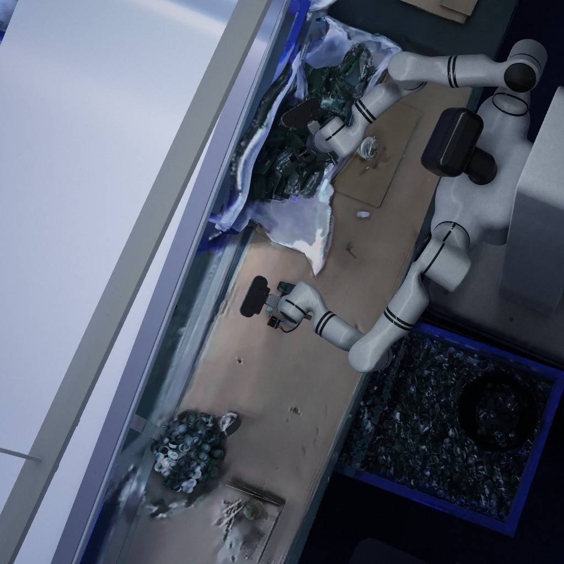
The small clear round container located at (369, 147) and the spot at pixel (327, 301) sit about 0.38 m from each other.
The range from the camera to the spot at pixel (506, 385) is 4.53 m.
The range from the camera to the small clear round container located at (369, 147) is 4.35 m.
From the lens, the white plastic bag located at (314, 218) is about 4.36 m away.
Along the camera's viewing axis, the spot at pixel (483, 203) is 3.92 m out.
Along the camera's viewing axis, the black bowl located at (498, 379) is 4.51 m out.
